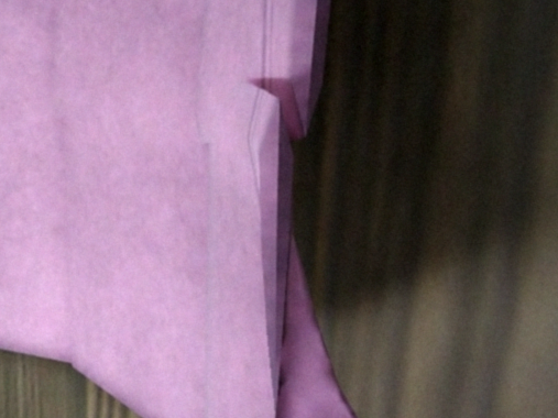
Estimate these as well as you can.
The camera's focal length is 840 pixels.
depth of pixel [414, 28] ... 18.4cm
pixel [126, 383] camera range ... 20.3cm
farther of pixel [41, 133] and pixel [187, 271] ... pixel [41, 133]
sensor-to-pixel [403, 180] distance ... 18.9cm
